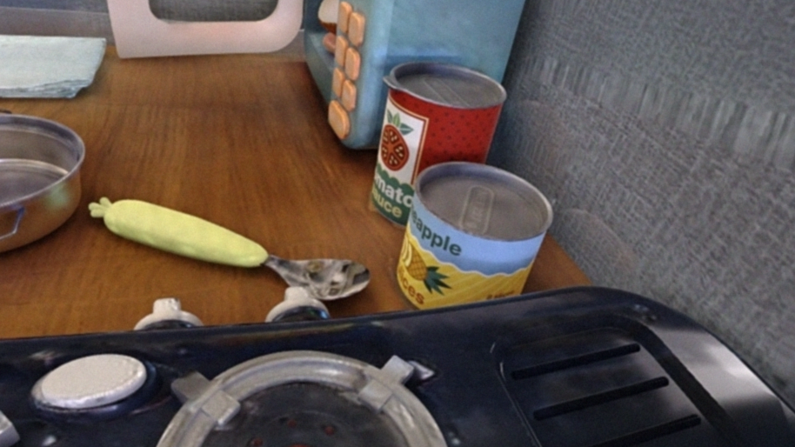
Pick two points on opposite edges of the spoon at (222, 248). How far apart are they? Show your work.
Physical span: about 15.0 cm
Edge pixels: (91, 211), (363, 288)
Span in the image = sqrt((363 - 91)^2 + (288 - 211)^2) = 283 px
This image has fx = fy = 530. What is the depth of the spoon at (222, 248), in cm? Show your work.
Distance = focal length * physical span / span in the image = 530 * 15.0 / 283 = 28.1 cm
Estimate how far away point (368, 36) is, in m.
0.33
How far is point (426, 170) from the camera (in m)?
0.27
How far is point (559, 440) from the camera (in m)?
0.17
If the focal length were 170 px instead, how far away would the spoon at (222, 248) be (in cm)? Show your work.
Distance = focal length * physical span / span in the image = 170 * 15.0 / 283 = 9.0 cm
